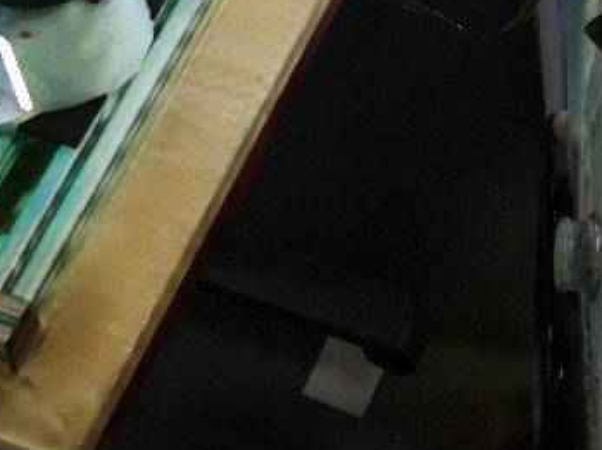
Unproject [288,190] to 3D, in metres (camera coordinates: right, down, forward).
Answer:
(-0.014, -0.040, 2.691)

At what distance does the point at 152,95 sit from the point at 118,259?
12.7cm

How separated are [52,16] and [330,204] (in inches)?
43.04

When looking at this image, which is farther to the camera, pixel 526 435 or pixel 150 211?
pixel 526 435

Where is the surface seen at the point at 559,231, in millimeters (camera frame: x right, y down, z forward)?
(170, 5, 1521)

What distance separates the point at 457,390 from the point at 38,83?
999 mm

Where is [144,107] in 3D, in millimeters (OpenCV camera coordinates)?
(-114, -85, 1689)

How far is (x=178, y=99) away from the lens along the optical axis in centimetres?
173.3

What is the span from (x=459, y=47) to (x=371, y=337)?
1.518ft

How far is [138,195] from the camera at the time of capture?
1.690 metres

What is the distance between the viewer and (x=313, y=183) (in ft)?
8.839

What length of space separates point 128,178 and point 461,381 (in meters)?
0.925

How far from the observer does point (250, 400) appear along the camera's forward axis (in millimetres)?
2552

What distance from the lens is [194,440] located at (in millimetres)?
2531

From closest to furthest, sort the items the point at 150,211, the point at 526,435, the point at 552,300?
the point at 552,300
the point at 150,211
the point at 526,435

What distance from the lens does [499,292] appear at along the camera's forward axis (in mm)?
2603

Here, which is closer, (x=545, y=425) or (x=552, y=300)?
(x=552, y=300)

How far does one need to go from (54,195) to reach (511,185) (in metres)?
1.112

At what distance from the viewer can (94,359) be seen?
5.314 ft

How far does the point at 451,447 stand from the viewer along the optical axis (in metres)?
2.507

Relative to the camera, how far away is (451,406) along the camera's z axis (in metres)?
2.533

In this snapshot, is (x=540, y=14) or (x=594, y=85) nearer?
(x=594, y=85)

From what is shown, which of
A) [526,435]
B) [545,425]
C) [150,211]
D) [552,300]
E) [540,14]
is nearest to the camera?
[552,300]
